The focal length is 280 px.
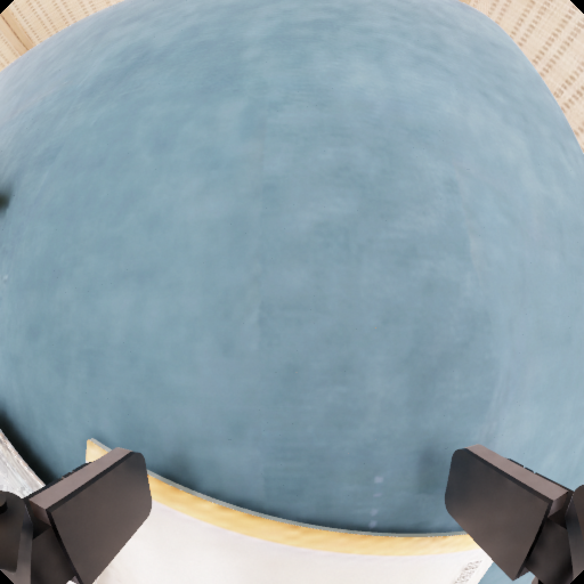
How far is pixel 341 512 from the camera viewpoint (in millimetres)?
82

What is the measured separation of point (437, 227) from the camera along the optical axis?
98mm

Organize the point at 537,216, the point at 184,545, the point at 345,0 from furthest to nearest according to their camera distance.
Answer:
the point at 345,0, the point at 537,216, the point at 184,545

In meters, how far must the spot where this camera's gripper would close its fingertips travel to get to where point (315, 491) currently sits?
0.028

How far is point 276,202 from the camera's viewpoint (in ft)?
0.323

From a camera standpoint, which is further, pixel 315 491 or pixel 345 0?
pixel 345 0

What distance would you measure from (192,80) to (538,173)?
7.80 inches

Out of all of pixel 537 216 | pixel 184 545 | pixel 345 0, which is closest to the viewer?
pixel 184 545

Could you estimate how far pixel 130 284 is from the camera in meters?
0.094

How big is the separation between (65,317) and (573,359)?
24.7 centimetres

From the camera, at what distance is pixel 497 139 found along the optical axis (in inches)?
4.17

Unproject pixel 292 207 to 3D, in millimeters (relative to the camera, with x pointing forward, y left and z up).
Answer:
(98, 0, 31)

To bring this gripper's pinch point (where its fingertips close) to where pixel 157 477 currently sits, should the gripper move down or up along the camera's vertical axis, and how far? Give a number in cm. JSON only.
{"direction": "down", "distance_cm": 1.7}

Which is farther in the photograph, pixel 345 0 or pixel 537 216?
pixel 345 0

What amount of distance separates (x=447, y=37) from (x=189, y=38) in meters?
0.185

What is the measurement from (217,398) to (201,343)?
20 mm

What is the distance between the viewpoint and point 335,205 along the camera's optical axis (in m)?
0.098

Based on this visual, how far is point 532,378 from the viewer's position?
88 mm

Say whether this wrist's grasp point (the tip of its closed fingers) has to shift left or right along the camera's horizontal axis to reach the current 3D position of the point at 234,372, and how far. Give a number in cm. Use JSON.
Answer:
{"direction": "left", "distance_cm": 2.2}

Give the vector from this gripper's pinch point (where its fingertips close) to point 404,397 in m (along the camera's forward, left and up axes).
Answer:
(0.025, -0.038, 0.016)

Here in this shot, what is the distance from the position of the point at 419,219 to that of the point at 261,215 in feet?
0.198

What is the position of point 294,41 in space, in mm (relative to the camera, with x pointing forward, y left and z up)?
(115, -2, 144)

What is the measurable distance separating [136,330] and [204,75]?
13.0cm

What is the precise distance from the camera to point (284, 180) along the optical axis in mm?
100

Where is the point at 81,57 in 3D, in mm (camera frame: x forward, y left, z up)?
(121, 173, 193)

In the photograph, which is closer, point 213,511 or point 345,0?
point 213,511

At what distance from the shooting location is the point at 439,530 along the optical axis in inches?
3.10
